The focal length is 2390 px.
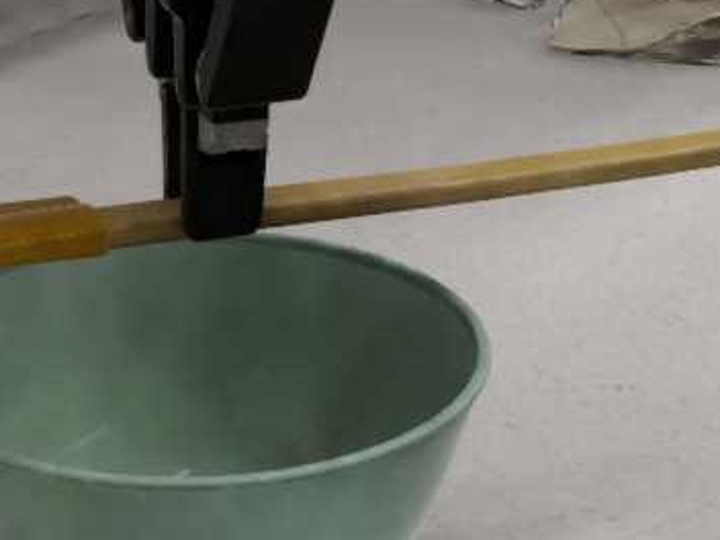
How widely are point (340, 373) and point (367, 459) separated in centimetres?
12.9

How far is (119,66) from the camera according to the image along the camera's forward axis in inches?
45.94

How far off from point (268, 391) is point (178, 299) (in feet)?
0.13

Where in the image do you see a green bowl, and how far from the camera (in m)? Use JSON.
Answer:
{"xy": [189, 461], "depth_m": 0.736}

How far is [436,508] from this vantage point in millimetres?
759

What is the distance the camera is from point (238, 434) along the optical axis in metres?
0.74

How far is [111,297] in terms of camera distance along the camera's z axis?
73.3 centimetres

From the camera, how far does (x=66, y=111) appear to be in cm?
110.5

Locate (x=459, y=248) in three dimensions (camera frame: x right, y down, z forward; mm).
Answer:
(40, -9, 958)

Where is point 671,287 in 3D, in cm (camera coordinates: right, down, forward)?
(12.0, 0.7, 92.5)

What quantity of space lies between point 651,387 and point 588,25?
1.319 feet

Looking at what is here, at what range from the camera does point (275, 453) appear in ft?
2.41

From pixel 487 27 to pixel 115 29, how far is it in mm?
191

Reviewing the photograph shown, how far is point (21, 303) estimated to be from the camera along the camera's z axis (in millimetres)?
716

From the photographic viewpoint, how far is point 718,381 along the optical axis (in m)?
0.85
